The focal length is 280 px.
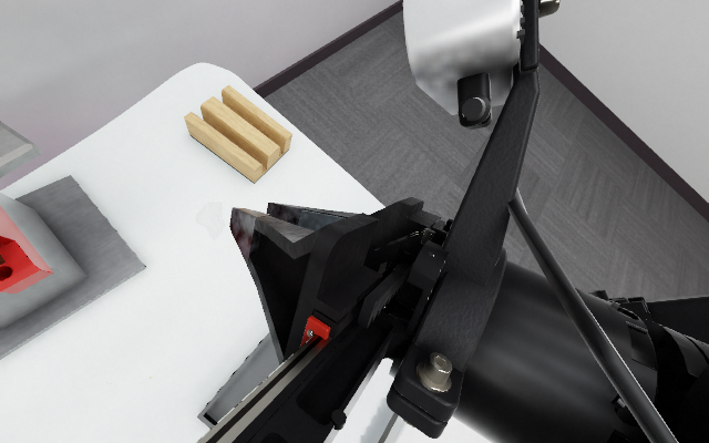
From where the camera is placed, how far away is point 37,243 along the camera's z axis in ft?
0.830

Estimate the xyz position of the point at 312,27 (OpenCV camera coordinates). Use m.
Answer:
(-0.173, -0.812, 1.170)

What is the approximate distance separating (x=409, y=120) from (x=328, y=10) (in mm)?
613

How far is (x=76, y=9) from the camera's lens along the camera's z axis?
1.744ft

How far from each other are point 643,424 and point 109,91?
3.224ft

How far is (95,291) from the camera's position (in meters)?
0.296

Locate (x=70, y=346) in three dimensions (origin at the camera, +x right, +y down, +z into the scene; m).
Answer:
(-0.288, 0.126, 0.284)

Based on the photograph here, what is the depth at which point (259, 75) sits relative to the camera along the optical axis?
3.685ft

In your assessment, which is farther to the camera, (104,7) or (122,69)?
(122,69)

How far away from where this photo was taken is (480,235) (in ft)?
0.250

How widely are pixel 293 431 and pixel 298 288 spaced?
0.214ft

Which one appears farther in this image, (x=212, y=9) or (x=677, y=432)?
(x=212, y=9)

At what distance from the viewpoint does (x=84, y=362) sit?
0.929 ft

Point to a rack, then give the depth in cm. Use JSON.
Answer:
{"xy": [263, 145], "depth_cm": 37.7}

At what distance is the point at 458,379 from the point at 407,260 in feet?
0.136

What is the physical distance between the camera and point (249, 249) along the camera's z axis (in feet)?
0.399

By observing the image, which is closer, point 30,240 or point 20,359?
point 30,240

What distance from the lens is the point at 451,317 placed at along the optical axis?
0.251 feet
